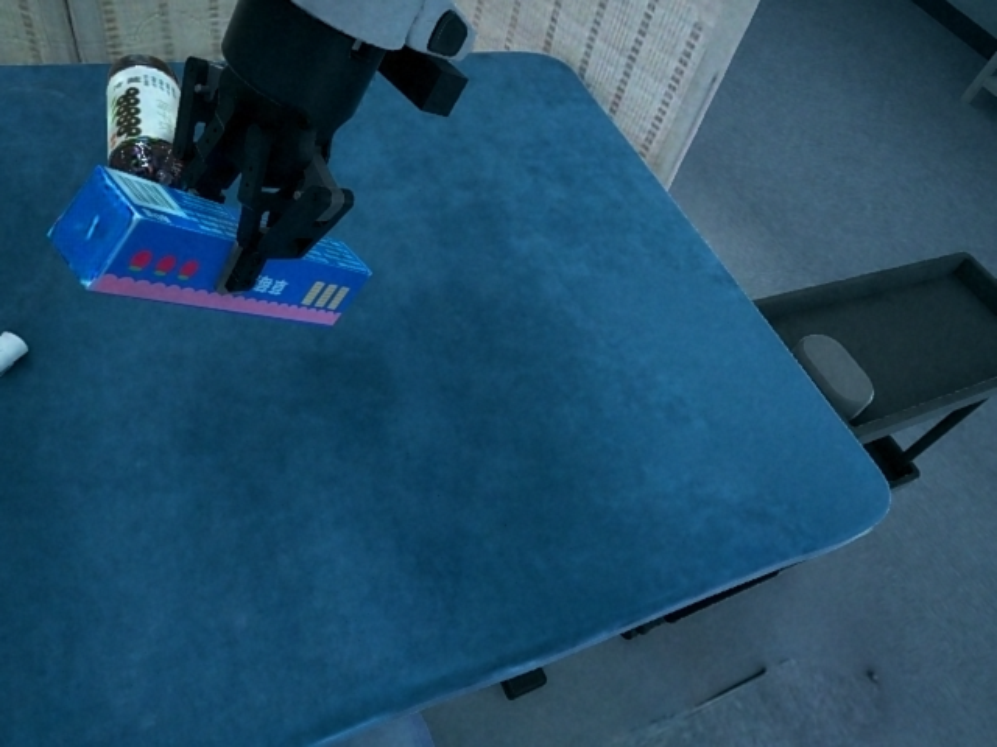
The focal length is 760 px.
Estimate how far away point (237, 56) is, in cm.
37.6
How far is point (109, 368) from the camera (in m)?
0.578
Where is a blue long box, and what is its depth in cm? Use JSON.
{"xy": [148, 249], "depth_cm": 39.5}
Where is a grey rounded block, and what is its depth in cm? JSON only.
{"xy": [841, 380], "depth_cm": 82.3}
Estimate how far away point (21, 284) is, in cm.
60.6
